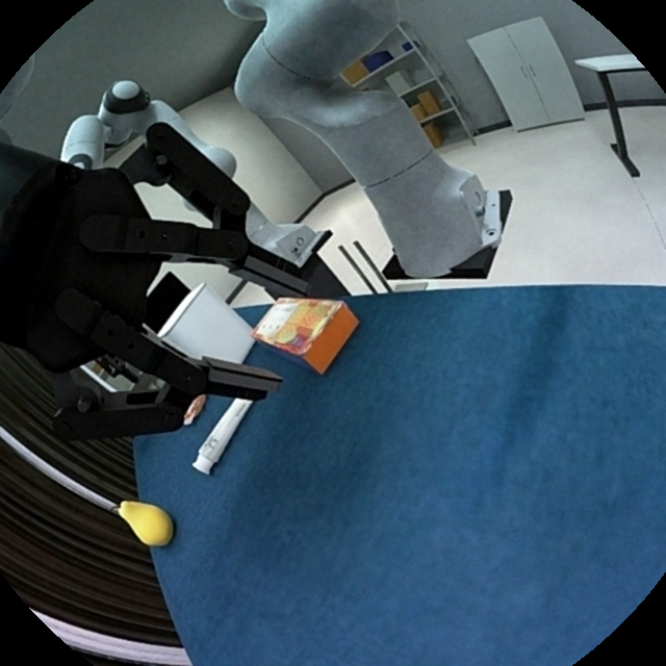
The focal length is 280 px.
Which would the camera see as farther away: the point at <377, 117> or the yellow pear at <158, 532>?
Looks like the yellow pear at <158, 532>.
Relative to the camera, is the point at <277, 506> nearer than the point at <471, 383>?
no
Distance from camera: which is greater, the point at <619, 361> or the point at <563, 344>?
That's the point at <563, 344>.
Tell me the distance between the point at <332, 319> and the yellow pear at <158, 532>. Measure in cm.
The distance is about 43.7 cm.
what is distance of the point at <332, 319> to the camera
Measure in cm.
Looks like 37.8 cm.
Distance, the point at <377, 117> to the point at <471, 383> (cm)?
I'd say 28.2 cm.
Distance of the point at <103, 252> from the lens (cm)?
It's roughly 7.6 cm from the lens.
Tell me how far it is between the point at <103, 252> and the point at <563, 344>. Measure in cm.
approx 31.2 cm
